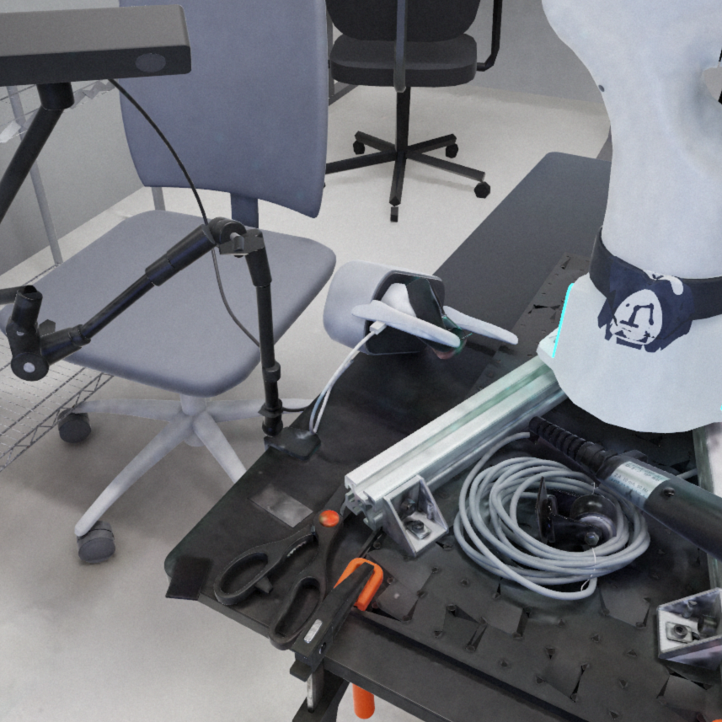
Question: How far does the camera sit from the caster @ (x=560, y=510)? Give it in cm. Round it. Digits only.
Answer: 63

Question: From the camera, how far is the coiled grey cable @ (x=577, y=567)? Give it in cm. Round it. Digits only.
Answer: 58

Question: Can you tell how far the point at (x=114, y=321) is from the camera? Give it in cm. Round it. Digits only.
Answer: 129

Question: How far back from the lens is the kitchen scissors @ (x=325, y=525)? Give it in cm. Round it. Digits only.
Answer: 64

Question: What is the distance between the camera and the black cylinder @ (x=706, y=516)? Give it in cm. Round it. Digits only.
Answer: 55

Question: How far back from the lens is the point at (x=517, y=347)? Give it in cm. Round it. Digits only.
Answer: 84

